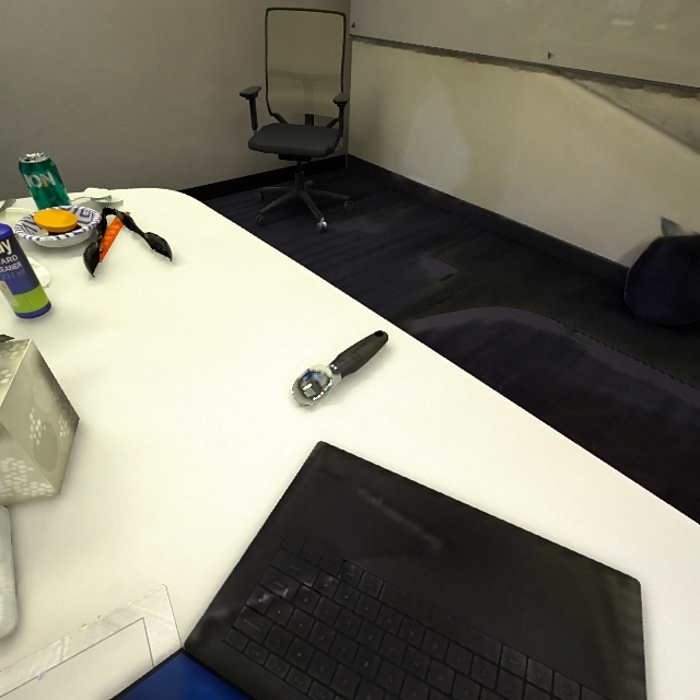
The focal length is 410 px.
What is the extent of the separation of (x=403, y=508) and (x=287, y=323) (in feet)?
1.175

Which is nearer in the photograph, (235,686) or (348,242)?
(235,686)

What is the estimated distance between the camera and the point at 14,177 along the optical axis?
2127mm

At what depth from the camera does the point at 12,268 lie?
595 millimetres

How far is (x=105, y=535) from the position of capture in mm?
407

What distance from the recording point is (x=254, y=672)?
12.61 inches

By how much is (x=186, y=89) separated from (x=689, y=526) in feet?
9.685

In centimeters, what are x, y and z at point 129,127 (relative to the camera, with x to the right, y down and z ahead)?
(-125.6, -126.9, 234.1)

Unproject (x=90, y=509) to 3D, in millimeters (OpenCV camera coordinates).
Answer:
(-269, 165, 426)

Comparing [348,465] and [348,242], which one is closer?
[348,465]

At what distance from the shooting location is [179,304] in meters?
0.697

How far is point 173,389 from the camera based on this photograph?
1.814 ft

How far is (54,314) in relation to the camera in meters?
0.661

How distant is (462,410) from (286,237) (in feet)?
7.102

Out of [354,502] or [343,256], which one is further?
[343,256]

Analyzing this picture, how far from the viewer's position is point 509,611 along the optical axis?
1.182 ft

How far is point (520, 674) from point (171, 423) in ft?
1.429
